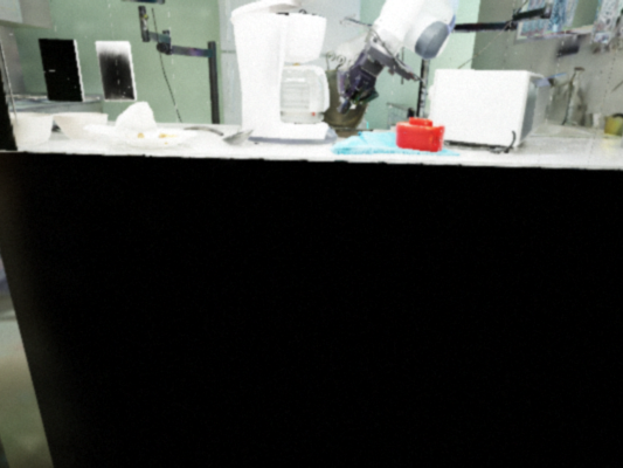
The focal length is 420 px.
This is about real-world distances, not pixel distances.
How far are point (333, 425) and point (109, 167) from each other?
2.884 feet

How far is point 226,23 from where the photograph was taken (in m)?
2.516

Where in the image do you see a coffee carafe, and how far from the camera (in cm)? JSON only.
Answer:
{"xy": [303, 82], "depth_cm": 104.9}

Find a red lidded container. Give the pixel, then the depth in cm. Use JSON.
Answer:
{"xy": [426, 136], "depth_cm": 100.7}

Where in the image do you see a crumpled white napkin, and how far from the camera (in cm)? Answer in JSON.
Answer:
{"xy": [135, 117], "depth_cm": 104.8}

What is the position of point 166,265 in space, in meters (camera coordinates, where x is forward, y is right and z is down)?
(1.016, -0.345, 0.074)

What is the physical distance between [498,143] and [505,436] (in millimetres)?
820

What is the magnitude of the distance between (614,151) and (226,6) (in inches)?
86.02

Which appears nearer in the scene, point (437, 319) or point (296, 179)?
point (296, 179)

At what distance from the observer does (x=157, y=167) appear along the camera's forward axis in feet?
3.069

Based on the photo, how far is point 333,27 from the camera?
254.7 cm

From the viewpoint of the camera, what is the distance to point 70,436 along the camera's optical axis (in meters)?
1.202

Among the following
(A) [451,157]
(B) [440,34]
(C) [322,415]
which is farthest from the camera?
(C) [322,415]

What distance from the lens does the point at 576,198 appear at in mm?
943

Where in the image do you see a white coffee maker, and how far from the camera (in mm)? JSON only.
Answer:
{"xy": [258, 75], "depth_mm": 1019}

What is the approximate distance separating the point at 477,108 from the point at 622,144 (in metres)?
0.534

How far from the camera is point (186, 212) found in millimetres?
970

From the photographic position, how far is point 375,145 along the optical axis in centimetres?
101.5

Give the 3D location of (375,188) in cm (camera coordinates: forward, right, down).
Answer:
(94.3, 14.5, -10.1)

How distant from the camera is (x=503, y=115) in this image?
1.048 meters

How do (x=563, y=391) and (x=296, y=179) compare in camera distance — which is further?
(x=563, y=391)

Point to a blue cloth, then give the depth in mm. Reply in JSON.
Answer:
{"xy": [365, 146], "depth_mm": 982}

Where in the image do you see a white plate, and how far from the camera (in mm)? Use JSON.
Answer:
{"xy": [172, 140], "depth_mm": 972}
